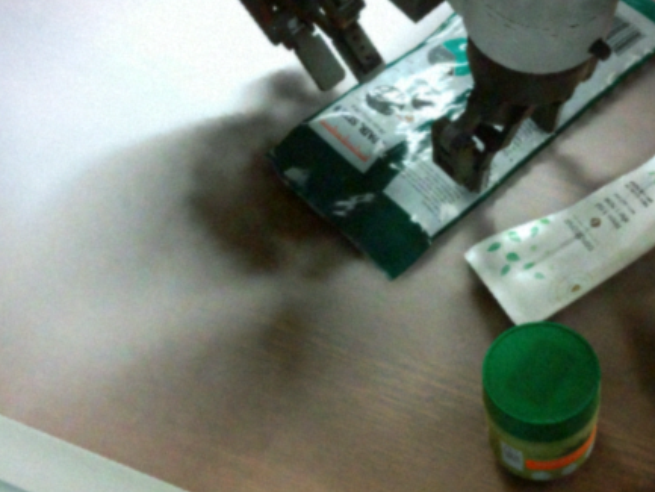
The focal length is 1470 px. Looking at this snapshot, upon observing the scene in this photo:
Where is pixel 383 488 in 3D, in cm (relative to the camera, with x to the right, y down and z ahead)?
(3.4, 14.8, 90.2)

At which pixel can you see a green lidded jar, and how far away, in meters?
(539, 462), 0.865 meters

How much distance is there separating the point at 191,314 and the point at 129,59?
0.777 ft

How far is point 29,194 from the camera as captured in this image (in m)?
1.060

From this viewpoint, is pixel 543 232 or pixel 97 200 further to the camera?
pixel 97 200

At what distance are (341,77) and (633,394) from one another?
0.316 meters

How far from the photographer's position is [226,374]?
959 millimetres

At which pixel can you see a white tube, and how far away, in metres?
[568,246], 0.955 metres

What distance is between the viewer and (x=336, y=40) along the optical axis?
0.988 meters

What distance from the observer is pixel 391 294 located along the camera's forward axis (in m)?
0.977

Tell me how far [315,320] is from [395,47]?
238 millimetres

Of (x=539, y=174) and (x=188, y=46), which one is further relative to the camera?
(x=188, y=46)

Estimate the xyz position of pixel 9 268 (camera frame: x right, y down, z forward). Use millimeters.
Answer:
(-222, 16, 1026)

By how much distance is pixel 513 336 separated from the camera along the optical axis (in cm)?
85.5

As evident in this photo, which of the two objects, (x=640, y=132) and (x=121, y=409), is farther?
(x=640, y=132)

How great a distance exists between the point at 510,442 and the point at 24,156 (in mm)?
437

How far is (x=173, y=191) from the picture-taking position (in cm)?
104.6

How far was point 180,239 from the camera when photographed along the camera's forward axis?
102.2 cm

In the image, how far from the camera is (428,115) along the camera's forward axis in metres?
1.035
